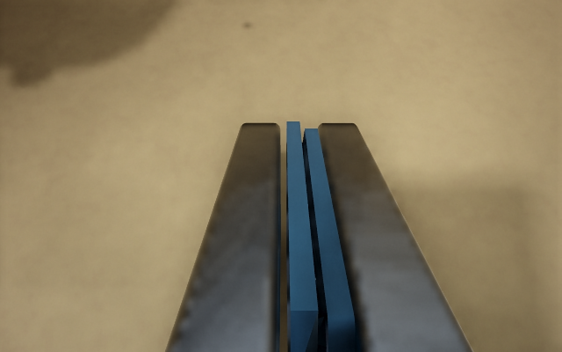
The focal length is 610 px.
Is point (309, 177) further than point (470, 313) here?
No

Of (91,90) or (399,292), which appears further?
(91,90)

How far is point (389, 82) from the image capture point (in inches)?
5.12

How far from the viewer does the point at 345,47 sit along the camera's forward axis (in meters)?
0.137

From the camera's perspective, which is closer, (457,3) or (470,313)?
(470,313)

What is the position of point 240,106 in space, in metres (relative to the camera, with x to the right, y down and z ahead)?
(-0.008, -0.014, 0.126)

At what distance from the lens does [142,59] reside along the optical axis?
0.135 m

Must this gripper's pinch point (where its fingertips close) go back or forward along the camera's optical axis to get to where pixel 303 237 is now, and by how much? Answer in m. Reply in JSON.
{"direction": "back", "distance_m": 0.041}

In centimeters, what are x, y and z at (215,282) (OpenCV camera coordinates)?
(-0.5, 0.8, 4.8)

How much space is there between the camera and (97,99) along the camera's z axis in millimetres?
127

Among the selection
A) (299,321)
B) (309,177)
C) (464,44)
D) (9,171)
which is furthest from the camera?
(464,44)

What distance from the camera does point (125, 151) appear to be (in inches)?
4.69

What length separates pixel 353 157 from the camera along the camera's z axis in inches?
3.03

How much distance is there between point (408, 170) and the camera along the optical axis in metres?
0.116

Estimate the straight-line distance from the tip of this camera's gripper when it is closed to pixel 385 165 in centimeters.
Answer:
2.7

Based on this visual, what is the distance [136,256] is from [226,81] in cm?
4.5

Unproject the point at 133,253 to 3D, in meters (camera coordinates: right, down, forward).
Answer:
(-0.026, 0.013, 0.106)

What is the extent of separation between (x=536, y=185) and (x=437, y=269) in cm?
2.7

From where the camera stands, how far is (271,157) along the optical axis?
77 mm

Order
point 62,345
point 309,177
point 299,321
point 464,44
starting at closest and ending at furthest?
point 299,321
point 309,177
point 62,345
point 464,44

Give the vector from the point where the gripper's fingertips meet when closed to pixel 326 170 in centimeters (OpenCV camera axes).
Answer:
(0.3, -0.2, -2.1)

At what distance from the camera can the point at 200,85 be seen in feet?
0.426

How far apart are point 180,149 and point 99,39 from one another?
39mm

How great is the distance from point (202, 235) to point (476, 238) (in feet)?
0.158

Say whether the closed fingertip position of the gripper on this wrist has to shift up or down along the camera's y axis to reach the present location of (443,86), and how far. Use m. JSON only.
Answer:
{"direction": "up", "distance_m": 0.020}

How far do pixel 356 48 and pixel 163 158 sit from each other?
5.0 centimetres

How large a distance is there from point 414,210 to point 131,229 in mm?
51
